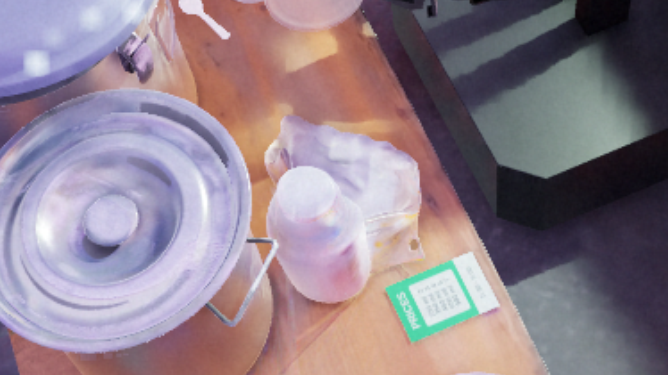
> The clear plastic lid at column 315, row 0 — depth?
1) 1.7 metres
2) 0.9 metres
1
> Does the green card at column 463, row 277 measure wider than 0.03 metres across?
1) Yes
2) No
1
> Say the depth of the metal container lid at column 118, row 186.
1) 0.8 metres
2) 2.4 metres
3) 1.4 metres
3
